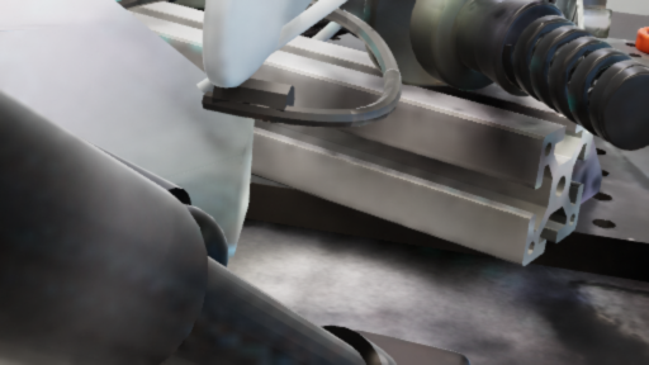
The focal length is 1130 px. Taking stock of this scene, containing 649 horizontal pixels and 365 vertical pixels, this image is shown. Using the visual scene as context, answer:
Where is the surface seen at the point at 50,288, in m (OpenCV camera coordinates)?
(-0.023, 0.009, 0.093)

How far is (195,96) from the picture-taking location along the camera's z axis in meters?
0.28

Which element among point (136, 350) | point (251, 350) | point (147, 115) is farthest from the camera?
point (147, 115)

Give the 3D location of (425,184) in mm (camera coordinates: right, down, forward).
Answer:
(30, 1, 338)

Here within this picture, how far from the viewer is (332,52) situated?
379mm

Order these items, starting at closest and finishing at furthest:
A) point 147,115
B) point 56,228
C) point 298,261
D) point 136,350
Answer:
point 56,228, point 136,350, point 147,115, point 298,261

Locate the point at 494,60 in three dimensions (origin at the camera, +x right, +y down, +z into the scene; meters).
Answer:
(0.048, -0.034, 0.319)

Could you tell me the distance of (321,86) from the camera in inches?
13.80

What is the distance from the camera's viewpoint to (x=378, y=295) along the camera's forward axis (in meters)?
0.34

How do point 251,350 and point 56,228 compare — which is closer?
point 56,228

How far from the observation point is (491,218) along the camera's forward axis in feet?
1.07

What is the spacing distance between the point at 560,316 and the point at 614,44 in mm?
316

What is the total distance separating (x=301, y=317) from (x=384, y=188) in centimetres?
17.6

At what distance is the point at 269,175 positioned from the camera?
37.1 centimetres

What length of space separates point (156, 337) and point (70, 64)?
149 millimetres

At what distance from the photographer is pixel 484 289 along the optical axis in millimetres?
346

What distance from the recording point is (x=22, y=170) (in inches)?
3.41

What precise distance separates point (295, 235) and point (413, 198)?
0.161ft

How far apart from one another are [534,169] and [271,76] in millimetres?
92

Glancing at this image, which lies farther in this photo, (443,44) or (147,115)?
(443,44)

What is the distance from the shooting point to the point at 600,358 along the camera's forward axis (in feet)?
1.02

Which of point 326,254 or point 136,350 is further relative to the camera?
point 326,254
